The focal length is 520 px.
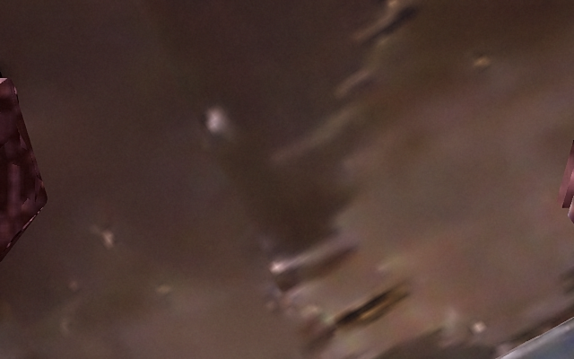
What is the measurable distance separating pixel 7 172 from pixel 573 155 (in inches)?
3.16

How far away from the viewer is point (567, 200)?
0.078m

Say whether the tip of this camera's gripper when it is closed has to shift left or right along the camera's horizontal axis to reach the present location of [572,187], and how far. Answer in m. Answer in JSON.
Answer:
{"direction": "right", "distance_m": 0.040}

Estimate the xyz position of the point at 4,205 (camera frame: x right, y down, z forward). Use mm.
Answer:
(-39, 4, 72)

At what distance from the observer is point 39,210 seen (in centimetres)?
8.2

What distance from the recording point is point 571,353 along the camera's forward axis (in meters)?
0.184

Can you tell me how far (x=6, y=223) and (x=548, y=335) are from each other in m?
0.177

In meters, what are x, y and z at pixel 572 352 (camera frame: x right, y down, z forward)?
(0.100, 0.060, 0.184)

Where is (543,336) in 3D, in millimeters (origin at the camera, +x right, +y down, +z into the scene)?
(89, 55, 183)

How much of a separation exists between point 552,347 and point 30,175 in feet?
0.585

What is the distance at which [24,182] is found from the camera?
0.077 m

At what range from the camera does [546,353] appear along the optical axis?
0.604 ft

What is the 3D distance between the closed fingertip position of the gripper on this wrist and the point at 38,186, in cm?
4.1

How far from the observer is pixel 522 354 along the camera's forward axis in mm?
184

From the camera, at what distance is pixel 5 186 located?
7.2 centimetres

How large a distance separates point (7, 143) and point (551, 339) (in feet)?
0.597

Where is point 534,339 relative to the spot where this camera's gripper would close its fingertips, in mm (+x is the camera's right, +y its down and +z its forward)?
(85, 62, 105)

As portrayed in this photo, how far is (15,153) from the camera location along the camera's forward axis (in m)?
0.075

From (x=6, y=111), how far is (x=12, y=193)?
0.011 m

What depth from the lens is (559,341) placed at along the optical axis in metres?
0.183
